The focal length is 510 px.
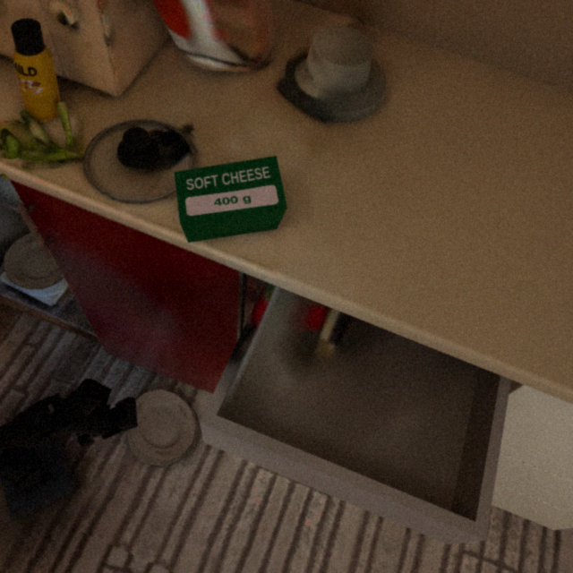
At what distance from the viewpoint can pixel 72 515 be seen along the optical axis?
1.257 meters

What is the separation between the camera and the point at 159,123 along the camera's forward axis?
0.810 m

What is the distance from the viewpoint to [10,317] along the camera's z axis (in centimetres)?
148.4

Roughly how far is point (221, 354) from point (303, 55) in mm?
619

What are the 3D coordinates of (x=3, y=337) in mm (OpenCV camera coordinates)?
(-801, 143, 1454)

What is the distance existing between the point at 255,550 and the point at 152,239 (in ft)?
2.849

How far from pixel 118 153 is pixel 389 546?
3.705 ft

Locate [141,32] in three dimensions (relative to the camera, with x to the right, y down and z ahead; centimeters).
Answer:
(-23.3, -40.6, 82.2)

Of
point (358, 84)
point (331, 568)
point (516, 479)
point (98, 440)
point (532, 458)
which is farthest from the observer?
point (98, 440)

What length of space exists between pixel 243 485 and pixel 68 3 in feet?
3.658

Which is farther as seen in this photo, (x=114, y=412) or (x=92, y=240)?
(x=114, y=412)

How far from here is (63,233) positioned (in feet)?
2.886

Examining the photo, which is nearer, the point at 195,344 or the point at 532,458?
the point at 532,458

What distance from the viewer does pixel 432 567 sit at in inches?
50.58

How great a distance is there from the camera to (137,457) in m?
1.298

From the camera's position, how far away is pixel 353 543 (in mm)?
1292

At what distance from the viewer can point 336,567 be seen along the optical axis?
1.262 meters

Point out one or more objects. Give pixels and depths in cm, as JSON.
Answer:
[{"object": "yellow mustard bottle", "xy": [35, 68], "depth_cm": 71.9}, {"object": "green container", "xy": [253, 194], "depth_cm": 69.3}, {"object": "glass pot lid", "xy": [112, 158], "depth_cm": 75.2}]
